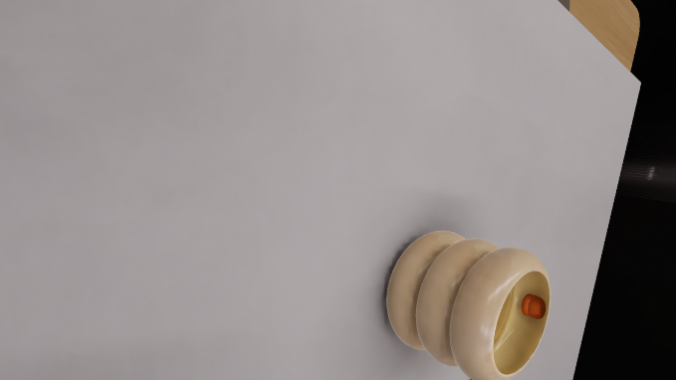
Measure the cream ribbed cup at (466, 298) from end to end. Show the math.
Actual size ~ 13.3 cm
Edge pixels: (396, 263), (542, 336)
Apparent size = sqrt((542 - 396)**2 + (336 - 263)**2) = 163 px
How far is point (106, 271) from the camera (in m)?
0.214
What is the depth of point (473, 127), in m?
0.390
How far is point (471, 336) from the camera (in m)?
0.287
